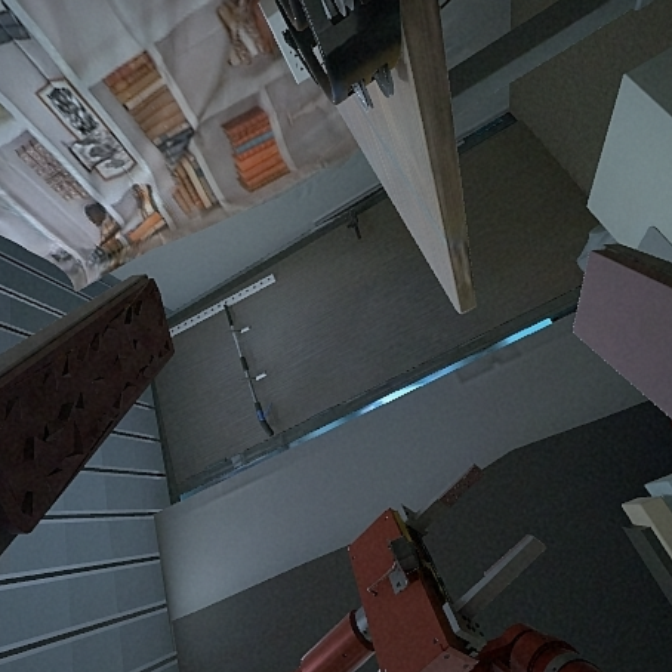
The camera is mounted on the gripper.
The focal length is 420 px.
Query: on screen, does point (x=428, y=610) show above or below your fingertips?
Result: below
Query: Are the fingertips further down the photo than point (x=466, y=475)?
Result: no
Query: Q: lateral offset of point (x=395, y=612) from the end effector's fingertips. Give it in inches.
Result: right by 1.9
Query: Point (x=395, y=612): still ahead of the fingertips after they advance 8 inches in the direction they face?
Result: no
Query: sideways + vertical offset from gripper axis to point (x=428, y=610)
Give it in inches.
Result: right by 2.9, down by 13.4
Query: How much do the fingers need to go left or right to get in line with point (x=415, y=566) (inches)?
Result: right by 2.6
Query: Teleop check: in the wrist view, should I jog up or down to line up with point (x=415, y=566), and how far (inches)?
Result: down by 13.0
